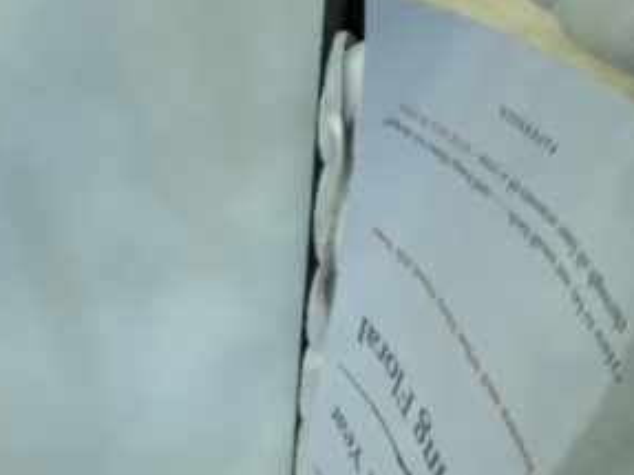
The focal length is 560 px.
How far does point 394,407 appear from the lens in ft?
0.637

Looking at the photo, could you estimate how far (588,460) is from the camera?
97 mm

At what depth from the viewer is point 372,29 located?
170 mm

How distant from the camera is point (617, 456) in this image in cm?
8.9

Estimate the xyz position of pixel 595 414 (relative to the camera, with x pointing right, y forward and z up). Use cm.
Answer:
(4.8, 9.8, -3.2)

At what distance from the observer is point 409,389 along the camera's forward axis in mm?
183

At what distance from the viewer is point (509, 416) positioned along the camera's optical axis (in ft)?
0.423

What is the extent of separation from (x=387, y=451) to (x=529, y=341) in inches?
3.70

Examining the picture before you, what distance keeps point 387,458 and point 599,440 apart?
11.5cm

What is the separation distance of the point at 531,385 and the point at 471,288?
0.113ft

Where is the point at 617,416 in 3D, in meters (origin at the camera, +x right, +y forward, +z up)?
(0.048, 0.092, -0.030)

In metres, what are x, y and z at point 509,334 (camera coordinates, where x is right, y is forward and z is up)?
(0.044, 0.133, -0.024)

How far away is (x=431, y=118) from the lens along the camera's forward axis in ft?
0.534

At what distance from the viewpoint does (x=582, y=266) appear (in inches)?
4.36

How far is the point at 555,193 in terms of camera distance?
12.3cm
